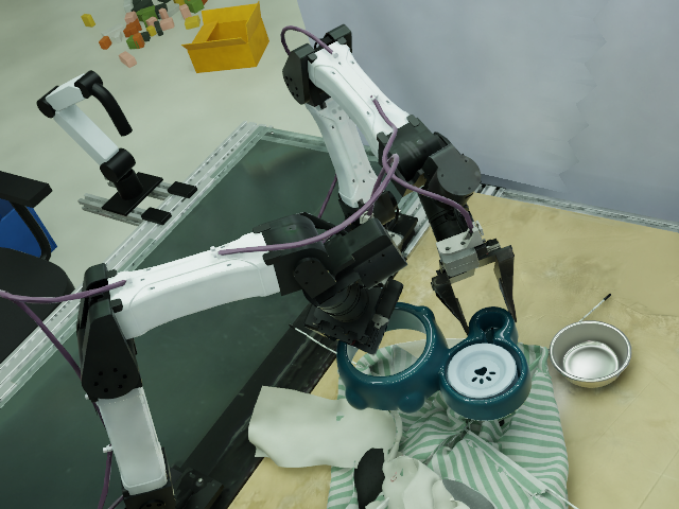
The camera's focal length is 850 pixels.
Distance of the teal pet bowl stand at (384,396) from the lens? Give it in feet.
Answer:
3.6 feet
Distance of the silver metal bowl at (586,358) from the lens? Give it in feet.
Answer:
4.3 feet
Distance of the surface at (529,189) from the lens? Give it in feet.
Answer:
5.5 feet
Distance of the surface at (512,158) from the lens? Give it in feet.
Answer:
5.3 feet
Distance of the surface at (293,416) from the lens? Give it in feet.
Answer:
4.3 feet
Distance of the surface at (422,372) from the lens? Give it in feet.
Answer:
3.6 feet
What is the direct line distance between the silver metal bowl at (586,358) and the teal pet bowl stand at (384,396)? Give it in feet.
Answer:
1.2 feet
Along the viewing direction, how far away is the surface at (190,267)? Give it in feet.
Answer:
3.1 feet
